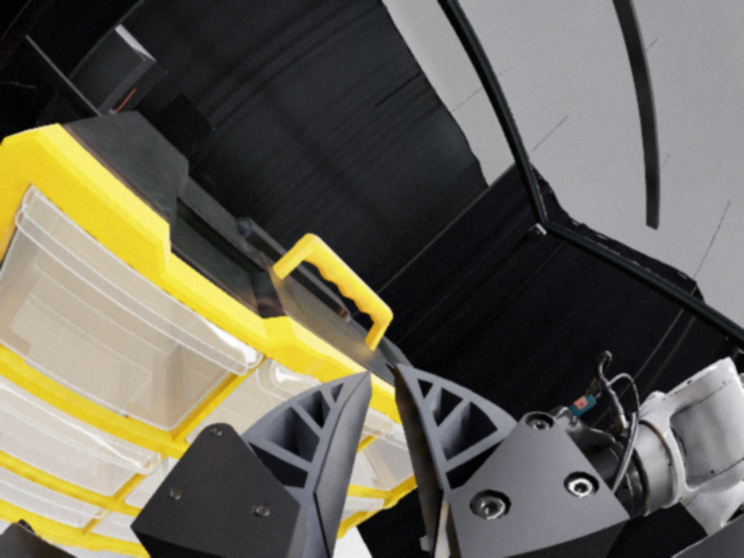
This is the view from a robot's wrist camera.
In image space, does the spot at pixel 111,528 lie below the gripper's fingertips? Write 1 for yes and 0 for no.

1.

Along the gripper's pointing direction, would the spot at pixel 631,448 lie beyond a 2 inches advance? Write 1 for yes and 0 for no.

0

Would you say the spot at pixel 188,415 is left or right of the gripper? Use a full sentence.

Aligning the TCP with the spot at pixel 188,415 requires a shift to the left.

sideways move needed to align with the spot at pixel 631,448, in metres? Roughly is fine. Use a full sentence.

To be in line with the spot at pixel 631,448, the fingertips should slide 0.18 metres right.

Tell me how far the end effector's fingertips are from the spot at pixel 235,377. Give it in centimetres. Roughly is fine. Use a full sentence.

The spot at pixel 235,377 is located 7 centimetres from the end effector's fingertips.

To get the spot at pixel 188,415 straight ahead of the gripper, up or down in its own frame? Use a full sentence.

In the gripper's frame, pointing straight at the spot at pixel 188,415 requires the gripper to move down.

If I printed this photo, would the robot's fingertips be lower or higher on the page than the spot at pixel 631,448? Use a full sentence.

The robot's fingertips are higher in the photo.

